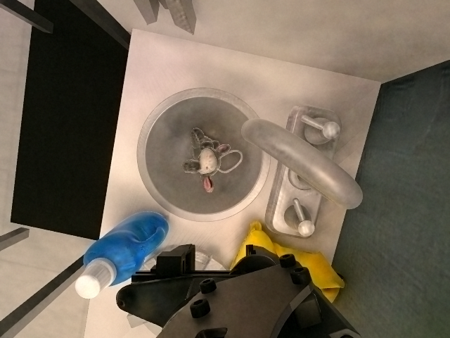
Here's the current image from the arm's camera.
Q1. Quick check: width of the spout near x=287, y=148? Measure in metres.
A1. 0.019 meters.

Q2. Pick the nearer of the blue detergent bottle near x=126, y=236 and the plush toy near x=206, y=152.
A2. The blue detergent bottle.

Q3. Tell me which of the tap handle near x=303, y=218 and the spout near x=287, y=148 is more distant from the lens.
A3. The tap handle.

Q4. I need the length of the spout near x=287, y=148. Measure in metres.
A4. 0.091 meters.

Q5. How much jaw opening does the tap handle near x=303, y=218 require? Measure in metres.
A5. 0.027 meters.

